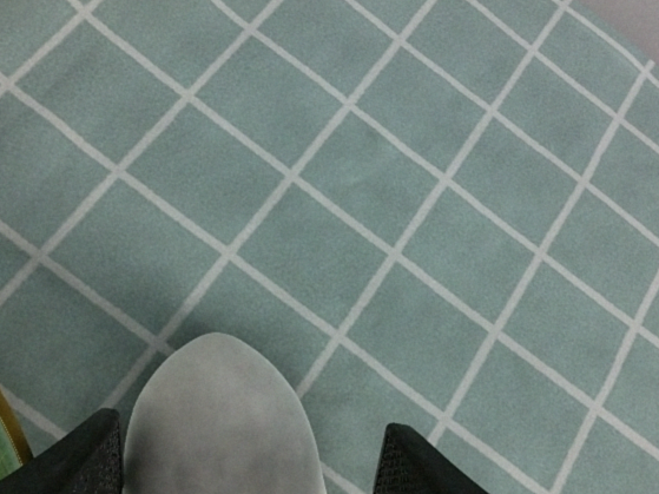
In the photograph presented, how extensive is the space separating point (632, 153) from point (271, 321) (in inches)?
6.99

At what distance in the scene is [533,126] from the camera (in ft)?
0.744

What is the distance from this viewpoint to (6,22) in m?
0.168

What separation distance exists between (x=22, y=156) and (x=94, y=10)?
6.3cm

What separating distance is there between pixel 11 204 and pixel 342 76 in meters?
0.132

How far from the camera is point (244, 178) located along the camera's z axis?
0.178 meters

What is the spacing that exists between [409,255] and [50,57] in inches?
5.80

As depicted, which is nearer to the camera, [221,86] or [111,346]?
[111,346]

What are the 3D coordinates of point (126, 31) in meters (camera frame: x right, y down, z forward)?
(-0.076, -0.078, 0.183)

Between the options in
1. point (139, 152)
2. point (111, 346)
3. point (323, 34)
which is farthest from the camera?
point (323, 34)

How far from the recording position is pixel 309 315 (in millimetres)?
167

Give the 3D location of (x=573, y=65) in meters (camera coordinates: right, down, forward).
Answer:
(0.103, -0.076, 0.246)

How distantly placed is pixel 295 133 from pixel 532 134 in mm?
102

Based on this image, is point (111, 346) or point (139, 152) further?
point (139, 152)

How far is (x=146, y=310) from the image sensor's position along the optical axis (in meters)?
0.150

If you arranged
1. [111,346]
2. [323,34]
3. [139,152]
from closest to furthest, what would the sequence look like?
[111,346]
[139,152]
[323,34]

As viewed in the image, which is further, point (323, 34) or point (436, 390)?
point (323, 34)

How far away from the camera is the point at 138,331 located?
0.147 metres

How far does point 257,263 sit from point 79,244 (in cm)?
6.0

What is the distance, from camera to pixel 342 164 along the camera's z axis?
192mm

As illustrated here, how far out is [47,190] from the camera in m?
0.153

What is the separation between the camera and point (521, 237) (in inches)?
8.15

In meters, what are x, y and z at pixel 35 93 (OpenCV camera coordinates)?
(-0.103, -0.053, 0.163)
